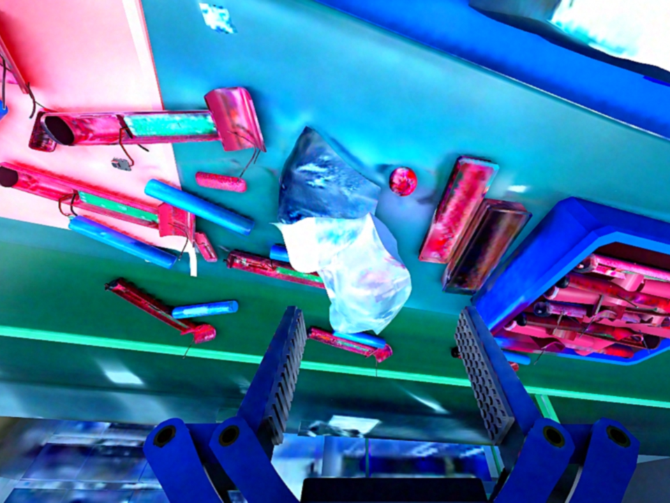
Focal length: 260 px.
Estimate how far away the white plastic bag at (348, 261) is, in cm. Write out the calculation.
True size ≈ 12.8 cm
Endpoints: (322, 279), (391, 233)
Apparent size = sqrt((391 - 322)^2 + (279 - 233)^2) = 83 px
Distance from the camera = focal length * true size / apparent size = 260 * 12.8 / 83 = 40.1 cm
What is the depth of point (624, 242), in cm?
33.0
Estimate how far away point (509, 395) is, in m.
0.097
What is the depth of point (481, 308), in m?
0.529
